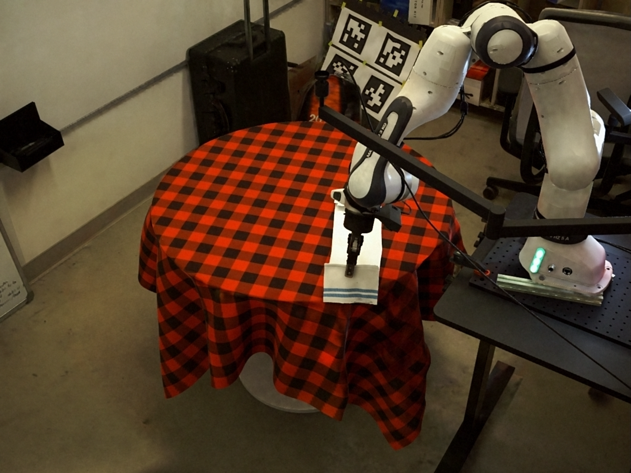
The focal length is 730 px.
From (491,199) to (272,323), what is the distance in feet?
5.83

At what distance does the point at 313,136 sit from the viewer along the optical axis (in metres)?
2.51

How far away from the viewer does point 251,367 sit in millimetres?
2643

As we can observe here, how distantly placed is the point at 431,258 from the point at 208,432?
0.98 m

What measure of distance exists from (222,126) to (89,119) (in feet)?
2.17

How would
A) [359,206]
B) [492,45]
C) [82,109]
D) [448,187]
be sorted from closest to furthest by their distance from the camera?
[448,187]
[492,45]
[359,206]
[82,109]

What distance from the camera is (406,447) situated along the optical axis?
7.882 ft

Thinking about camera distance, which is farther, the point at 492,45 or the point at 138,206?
the point at 138,206

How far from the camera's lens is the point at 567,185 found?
1.55 metres

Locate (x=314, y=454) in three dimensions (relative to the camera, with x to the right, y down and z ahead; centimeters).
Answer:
(-0.4, 71.3, 238.5)

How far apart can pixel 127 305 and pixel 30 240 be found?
479mm

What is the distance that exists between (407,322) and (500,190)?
5.562ft

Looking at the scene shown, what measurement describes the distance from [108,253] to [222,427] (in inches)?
42.83

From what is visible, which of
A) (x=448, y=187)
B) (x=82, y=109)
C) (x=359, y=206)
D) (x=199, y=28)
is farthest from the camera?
(x=199, y=28)

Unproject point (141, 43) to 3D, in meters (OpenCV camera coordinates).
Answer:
(-0.734, -0.817, 3.076)

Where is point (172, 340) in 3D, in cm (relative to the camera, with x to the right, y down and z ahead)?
(-43.2, 31.6, 220.5)

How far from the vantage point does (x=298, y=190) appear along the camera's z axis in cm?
226.4

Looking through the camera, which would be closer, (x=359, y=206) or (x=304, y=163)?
(x=359, y=206)

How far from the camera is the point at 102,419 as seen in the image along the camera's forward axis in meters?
2.49

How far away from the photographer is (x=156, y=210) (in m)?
2.19

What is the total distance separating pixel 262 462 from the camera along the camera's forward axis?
2359mm

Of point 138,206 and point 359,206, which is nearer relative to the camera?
point 359,206

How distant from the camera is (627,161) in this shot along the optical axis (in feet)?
9.30
